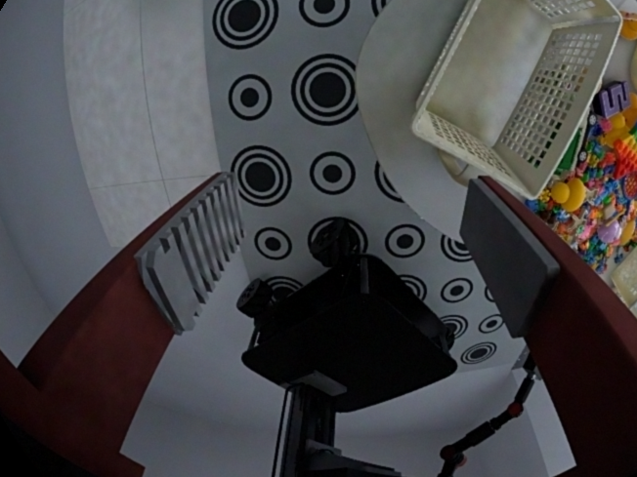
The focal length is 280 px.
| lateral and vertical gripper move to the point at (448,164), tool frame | right 95 millimetres; down 52 millimetres |
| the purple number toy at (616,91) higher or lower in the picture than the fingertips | higher |
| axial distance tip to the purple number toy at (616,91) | 236 millimetres |
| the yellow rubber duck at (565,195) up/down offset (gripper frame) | down 98 millimetres |
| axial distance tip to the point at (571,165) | 227 millimetres |
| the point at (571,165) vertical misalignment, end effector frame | down 50 millimetres |
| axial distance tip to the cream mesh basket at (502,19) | 262 millimetres |
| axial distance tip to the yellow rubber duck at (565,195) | 234 millimetres |
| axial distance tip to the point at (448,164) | 204 millimetres |
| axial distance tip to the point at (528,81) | 262 millimetres |
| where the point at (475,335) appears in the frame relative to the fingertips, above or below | below |
